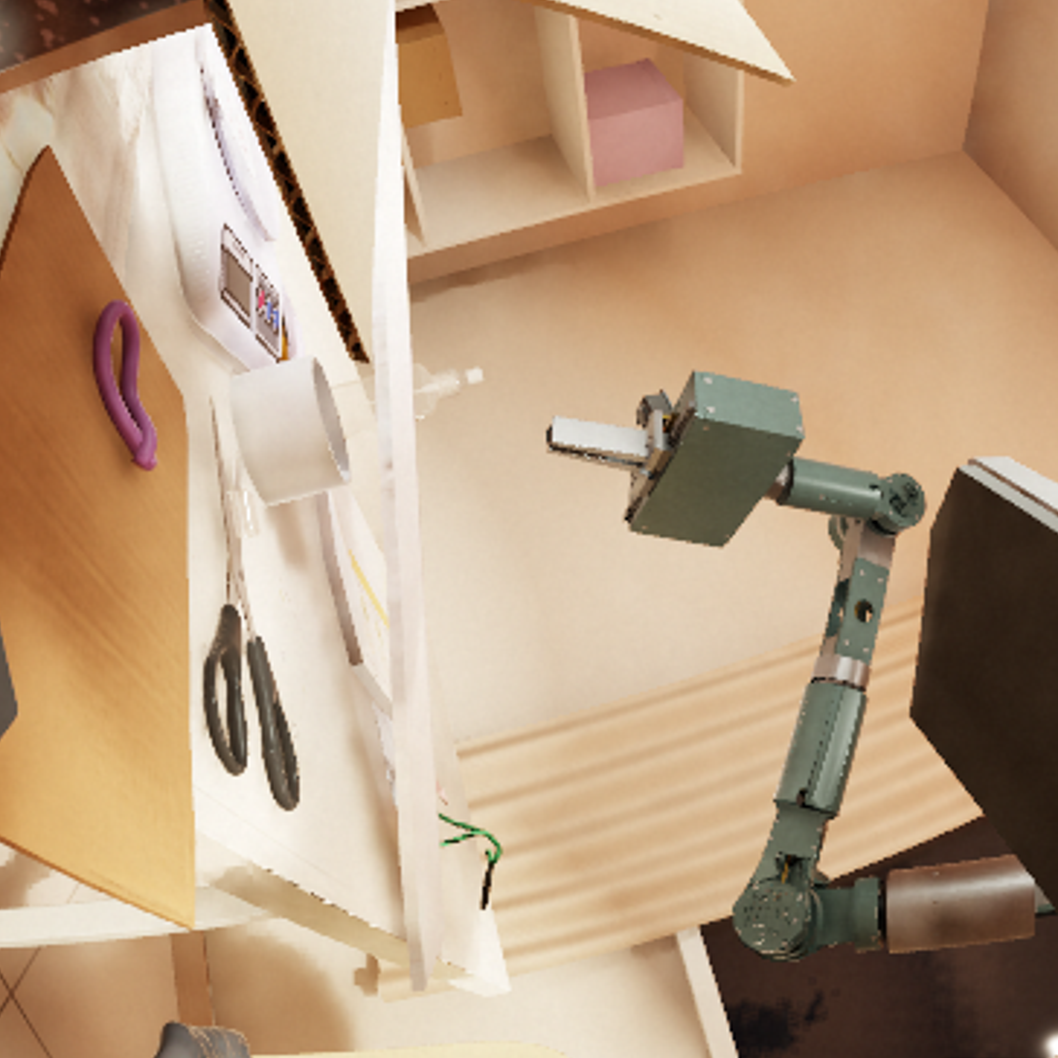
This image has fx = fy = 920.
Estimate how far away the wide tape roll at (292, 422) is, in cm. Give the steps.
Real span: about 7.5 cm
Edges: (271, 366), (306, 496)
Span in the image = sqrt((306 - 271)^2 + (496 - 366)^2) = 135 px
Depth = focal length * real span / span in the image = 920 * 7.5 / 135 = 51.1 cm
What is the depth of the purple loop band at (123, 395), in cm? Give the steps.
Real span: about 5.3 cm
Edges: (108, 302), (135, 464)
Span in the image = sqrt((135 - 108)^2 + (464 - 302)^2) = 164 px
Depth = focal length * real span / span in the image = 920 * 5.3 / 164 = 29.7 cm
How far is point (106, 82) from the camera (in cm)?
37.7
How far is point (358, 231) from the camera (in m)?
0.131
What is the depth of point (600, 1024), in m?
1.426
